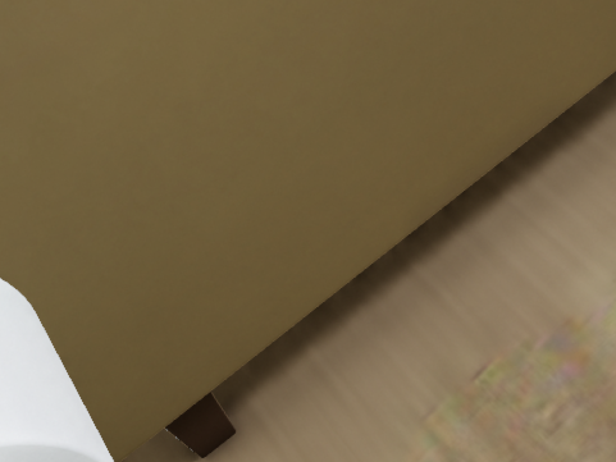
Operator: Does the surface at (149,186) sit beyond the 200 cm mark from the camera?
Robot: No.
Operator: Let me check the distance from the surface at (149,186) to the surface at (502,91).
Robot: 27.4 cm.
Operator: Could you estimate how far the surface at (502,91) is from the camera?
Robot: 95.8 cm.
